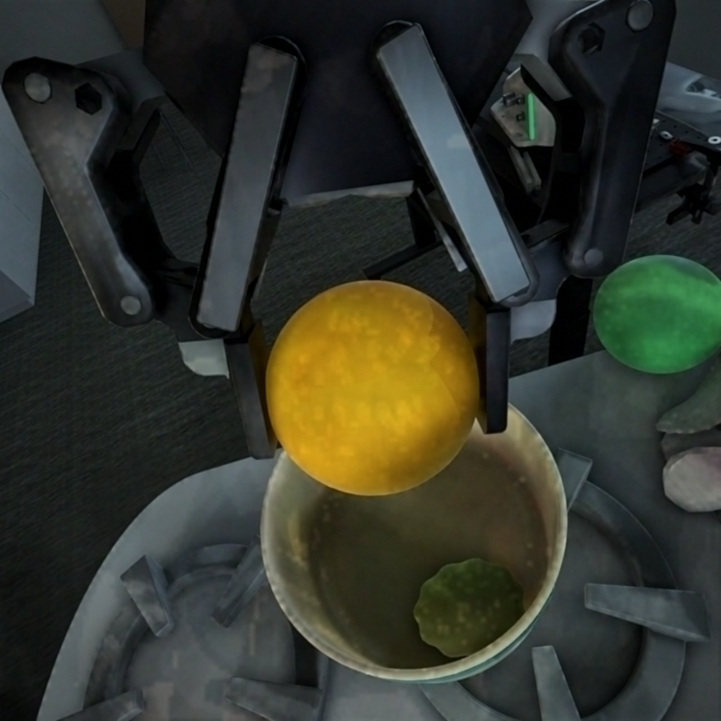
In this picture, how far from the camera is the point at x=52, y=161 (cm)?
Roughly 10.5 centimetres.

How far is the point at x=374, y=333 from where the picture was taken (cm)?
Roughly 12.1 centimetres.

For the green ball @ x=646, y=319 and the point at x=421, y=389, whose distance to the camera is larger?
The green ball @ x=646, y=319.

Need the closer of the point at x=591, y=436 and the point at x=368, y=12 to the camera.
The point at x=368, y=12.

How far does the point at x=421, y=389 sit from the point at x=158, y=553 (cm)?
Roughly 26.1 centimetres.

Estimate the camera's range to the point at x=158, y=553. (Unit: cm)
Roughly 30.5 centimetres.

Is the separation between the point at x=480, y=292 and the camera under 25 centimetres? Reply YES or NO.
YES.

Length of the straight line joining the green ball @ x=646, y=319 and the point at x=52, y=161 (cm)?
Roughly 26.3 centimetres.

